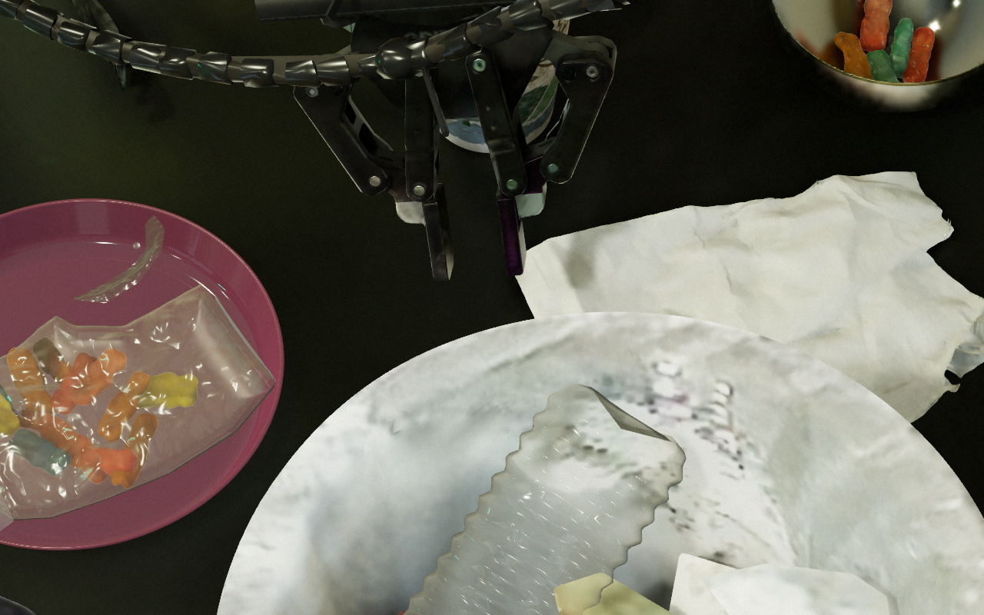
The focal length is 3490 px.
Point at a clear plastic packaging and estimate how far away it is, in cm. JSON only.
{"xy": [578, 511], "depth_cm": 123.1}
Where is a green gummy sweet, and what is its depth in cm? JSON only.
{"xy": [896, 58], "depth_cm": 165.8}
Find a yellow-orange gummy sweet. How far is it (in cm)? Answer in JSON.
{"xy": [858, 59], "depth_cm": 165.6}
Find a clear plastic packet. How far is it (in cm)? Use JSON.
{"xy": [108, 387], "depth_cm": 154.2}
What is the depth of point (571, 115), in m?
1.45
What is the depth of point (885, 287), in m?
1.58
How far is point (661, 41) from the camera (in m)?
1.68
